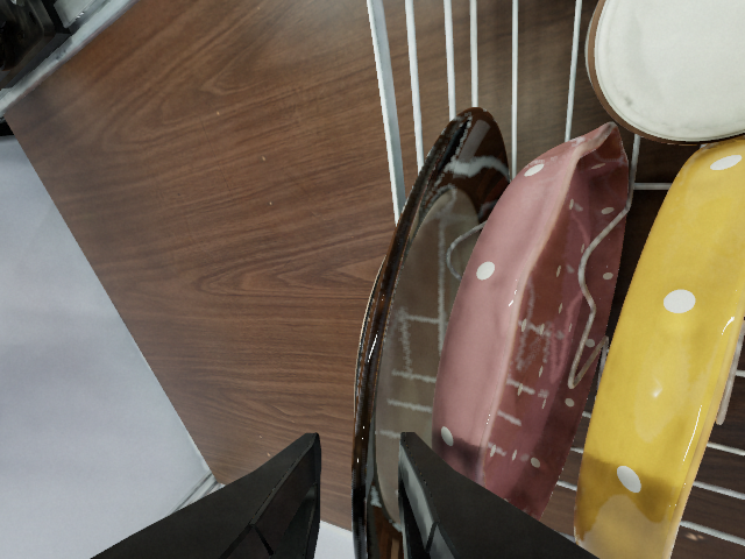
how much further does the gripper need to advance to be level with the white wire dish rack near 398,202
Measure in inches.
3

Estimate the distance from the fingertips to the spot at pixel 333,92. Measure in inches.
11

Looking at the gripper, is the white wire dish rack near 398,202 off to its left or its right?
right

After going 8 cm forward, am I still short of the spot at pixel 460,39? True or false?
true

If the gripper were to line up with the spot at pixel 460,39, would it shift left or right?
right

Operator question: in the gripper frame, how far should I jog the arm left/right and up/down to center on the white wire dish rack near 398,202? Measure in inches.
1 to the right and 3 up

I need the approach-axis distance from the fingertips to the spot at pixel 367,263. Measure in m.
0.25

